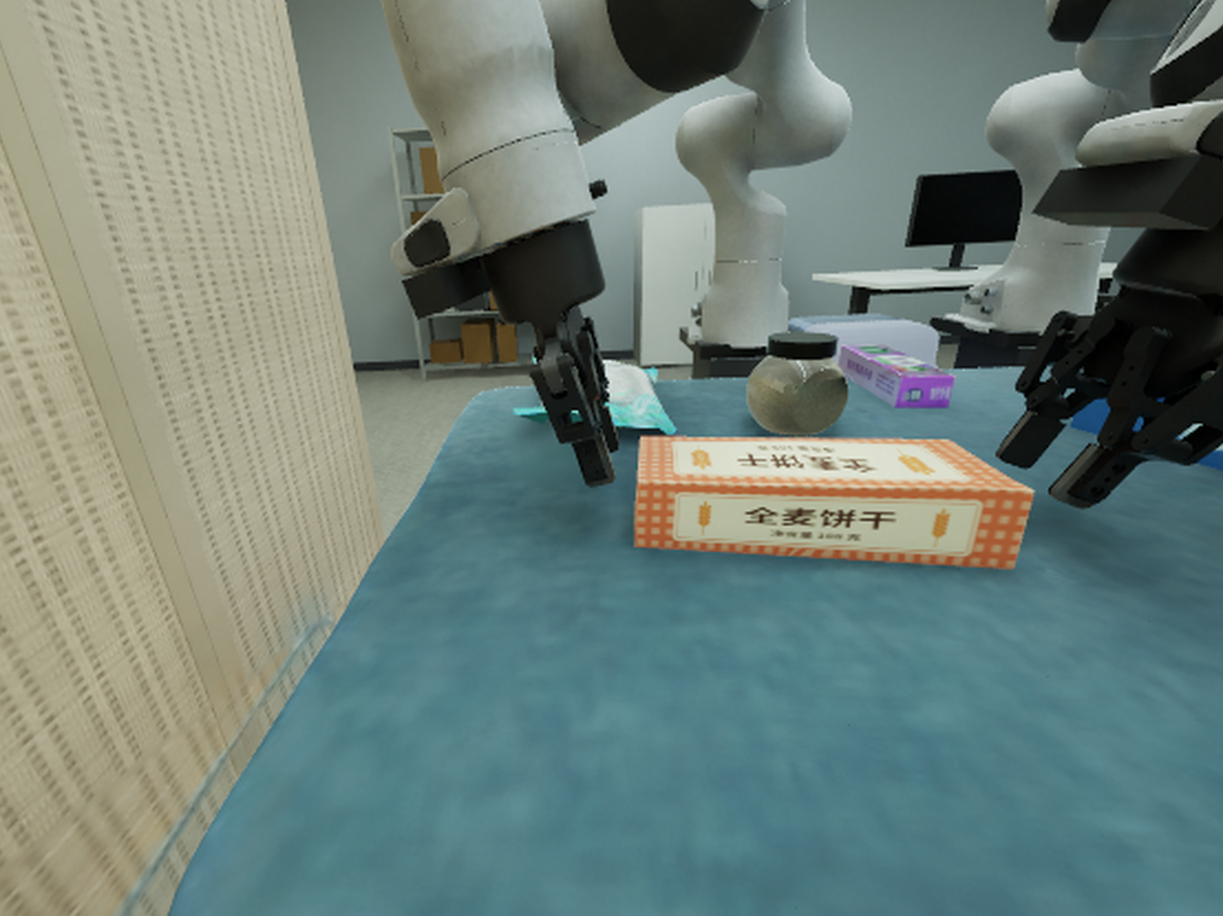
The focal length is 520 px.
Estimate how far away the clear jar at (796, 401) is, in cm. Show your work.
True span ≈ 7.5 cm
Edge pixels: (796, 359), (796, 434)
Span in pixels = 434 - 359 = 75 px
Depth = focal length × true span / span in pixels = 520 × 7.5 / 75 = 52.0 cm
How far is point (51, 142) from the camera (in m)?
0.490
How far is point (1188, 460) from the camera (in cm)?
27.0
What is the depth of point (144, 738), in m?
0.586
